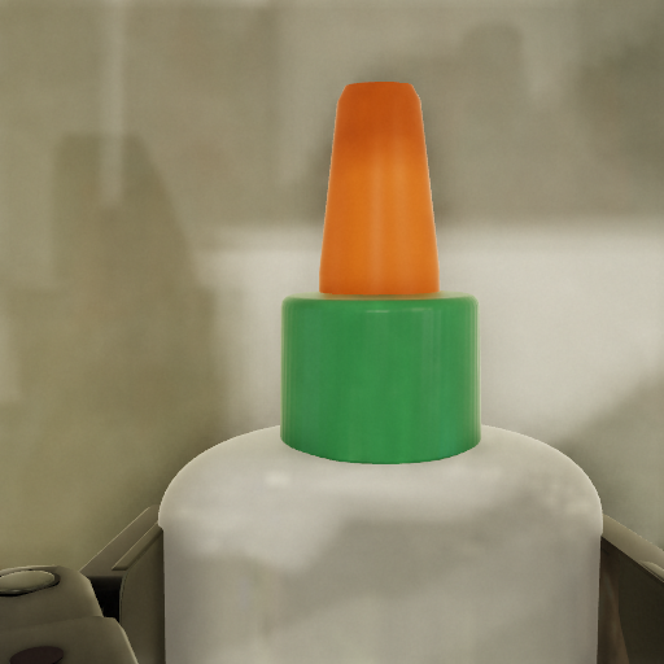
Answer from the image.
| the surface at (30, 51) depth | 13.6 centimetres. |
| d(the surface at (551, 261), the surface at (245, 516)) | 7.2 centimetres. |
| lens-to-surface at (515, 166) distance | 13.2 centimetres. |
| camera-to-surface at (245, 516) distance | 9.1 centimetres. |
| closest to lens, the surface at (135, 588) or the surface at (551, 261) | The surface at (135, 588). |
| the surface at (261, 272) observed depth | 13.3 centimetres. |
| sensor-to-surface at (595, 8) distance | 13.3 centimetres. |
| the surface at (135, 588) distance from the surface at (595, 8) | 12.0 centimetres. |
